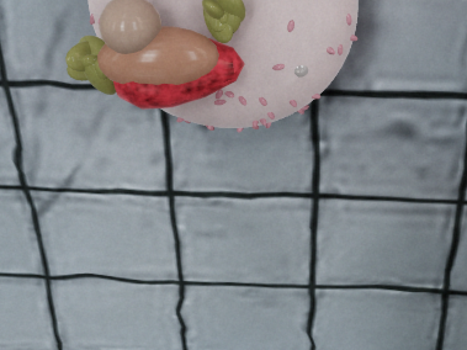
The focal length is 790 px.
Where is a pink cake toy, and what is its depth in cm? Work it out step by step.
Pixel: (208, 30)
Endpoints: (90, 17), (357, 17)
Apparent span = 357 − 90 = 267 px
Real span ≈ 6.5 cm
Depth = focal length × real span / apparent span = 790 × 6.5 / 267 = 19.2 cm
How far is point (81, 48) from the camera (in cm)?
18.1
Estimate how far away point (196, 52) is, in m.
0.18
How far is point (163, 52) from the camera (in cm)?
17.6
